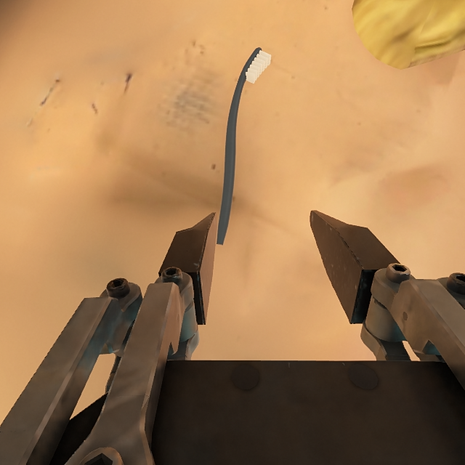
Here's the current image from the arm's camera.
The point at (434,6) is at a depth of 22.7 cm.
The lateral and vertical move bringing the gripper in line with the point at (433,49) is 15.1 cm right and 8.4 cm up.
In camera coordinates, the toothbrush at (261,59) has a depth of 24.5 cm.
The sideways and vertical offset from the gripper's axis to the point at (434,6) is 14.5 cm right and 11.5 cm up.
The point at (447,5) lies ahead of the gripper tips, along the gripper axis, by 16.5 cm.
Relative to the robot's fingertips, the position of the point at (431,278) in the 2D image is lower.
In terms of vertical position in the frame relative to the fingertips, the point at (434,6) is further up.
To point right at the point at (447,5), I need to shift 15.7 cm right and 11.5 cm up.
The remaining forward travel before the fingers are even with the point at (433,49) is 15.8 cm.
